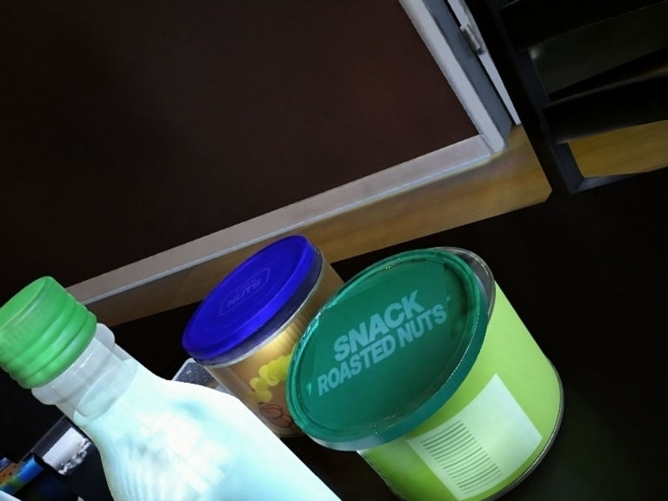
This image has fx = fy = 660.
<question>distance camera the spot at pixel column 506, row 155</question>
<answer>2.01 meters</answer>
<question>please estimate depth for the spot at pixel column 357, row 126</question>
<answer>2.19 meters</answer>
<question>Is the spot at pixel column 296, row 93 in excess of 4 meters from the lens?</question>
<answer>no</answer>
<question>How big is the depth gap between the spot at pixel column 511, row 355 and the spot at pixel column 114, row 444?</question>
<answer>0.05 meters</answer>
